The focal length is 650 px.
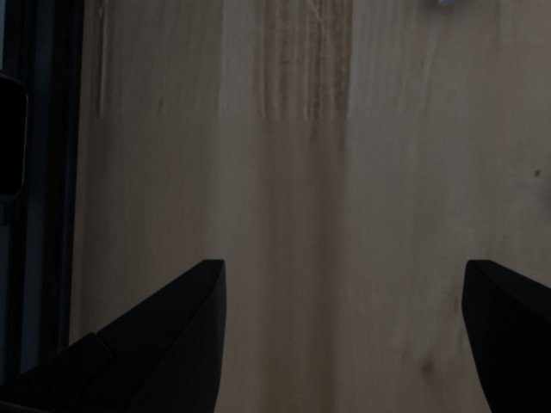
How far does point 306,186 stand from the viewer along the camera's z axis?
0.22 m

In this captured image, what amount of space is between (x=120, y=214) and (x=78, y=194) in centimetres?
1.8

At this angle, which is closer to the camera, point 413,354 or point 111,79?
point 413,354

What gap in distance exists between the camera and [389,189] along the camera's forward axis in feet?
0.70

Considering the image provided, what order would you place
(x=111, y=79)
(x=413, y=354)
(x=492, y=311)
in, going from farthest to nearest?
1. (x=111, y=79)
2. (x=413, y=354)
3. (x=492, y=311)

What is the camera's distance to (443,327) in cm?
21.0

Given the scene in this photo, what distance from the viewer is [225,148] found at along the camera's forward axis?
227 mm

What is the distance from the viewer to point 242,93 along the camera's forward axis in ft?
0.74

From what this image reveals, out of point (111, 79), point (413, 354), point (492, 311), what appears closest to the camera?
point (492, 311)

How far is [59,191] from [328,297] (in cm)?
10.3

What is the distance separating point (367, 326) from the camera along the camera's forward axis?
215mm

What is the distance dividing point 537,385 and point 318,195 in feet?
0.46

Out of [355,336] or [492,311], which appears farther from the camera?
[355,336]

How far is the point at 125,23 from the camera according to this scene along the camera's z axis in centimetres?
23.6

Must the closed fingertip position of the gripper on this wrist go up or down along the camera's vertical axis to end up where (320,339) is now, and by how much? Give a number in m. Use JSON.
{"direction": "down", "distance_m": 0.030}

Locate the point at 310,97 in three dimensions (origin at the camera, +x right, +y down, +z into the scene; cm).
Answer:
(1.2, -3.7, 22.1)

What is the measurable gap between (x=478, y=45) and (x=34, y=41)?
0.498 ft

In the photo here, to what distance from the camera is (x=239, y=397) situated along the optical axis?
223 mm

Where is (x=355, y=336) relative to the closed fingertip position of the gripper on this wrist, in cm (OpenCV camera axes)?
(1.5, 2.9, 10.4)

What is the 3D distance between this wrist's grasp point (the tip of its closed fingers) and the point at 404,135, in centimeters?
11.4

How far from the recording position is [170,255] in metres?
0.23

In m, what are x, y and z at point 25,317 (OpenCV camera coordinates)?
(-0.085, 0.037, 0.219)

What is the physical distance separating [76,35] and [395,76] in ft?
0.38

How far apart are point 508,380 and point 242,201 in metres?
0.14

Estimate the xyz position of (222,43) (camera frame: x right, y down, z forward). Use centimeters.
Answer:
(-1.9, -5.7, 22.8)

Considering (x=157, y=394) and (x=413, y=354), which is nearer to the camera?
(x=157, y=394)

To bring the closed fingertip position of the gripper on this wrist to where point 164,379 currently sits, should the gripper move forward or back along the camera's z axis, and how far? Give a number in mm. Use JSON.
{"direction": "back", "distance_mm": 40}
